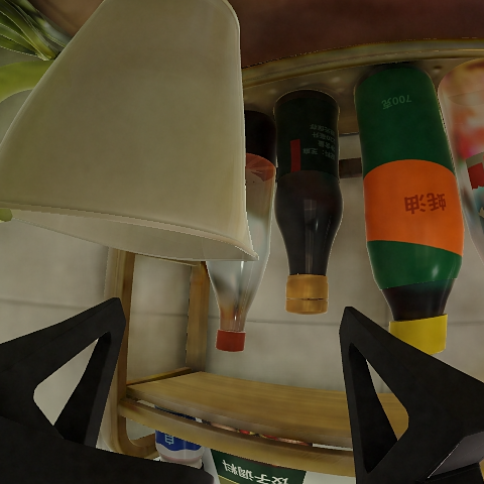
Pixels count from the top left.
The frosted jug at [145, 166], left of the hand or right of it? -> Left
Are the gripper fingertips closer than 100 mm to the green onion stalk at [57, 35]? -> No
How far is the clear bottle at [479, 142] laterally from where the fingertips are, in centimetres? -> Right by 17.8 cm
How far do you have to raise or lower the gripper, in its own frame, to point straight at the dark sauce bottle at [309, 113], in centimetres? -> Up by 6.2 cm
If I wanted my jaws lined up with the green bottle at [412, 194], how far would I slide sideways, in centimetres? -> Right by 11.8 cm
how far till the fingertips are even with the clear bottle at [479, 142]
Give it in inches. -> ~4.3 in
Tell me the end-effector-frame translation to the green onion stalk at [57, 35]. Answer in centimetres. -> Left by 14.0 cm, up by 13.9 cm, forward by 12.5 cm
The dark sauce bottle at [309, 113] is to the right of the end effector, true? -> Yes
